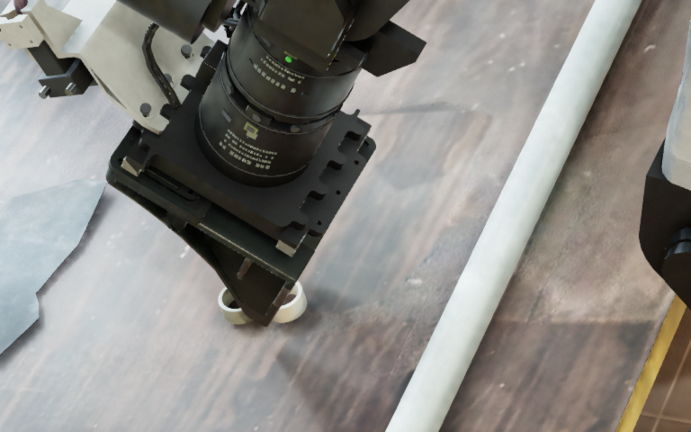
How far back from the lens is the long white plastic pipe located at column 450, row 360? Round it.

around 1.3 metres

Estimate depth: the point at column 546, row 340. Round it.

around 1.3 metres

If I'm looking through this camera, how far away is the point at column 94, row 49? Round it.

around 1.2 metres

Please report the distance between the lens and the point at column 626, row 252. Round it.

around 1.3 metres

